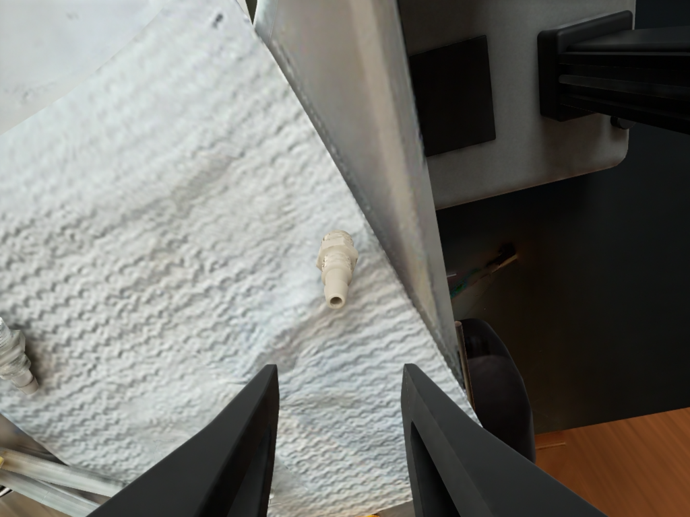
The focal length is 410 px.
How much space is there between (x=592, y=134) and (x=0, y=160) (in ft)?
3.209

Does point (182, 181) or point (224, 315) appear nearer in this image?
point (182, 181)

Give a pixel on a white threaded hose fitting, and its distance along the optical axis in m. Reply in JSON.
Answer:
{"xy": [335, 282], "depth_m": 0.132}

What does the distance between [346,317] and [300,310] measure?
0.021 meters

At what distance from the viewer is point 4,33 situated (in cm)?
27.9

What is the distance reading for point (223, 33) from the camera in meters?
0.135

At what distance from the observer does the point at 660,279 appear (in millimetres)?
1240

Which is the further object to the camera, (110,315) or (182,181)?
(110,315)

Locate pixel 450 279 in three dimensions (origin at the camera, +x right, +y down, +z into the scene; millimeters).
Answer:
(318, 64, 1235)

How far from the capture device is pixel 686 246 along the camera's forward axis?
1.191 metres

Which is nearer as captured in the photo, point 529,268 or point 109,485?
point 109,485

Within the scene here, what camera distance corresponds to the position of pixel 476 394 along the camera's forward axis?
3.319 feet

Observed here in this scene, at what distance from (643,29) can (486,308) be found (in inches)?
32.48

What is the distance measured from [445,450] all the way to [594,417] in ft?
5.830

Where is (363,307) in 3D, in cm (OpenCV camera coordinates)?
(0.8, 2.2, 18.3)

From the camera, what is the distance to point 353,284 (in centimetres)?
17.7

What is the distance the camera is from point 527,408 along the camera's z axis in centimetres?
99.1

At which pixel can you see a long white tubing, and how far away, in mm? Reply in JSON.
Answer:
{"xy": [101, 484], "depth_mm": 229}

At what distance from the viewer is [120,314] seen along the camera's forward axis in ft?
0.603
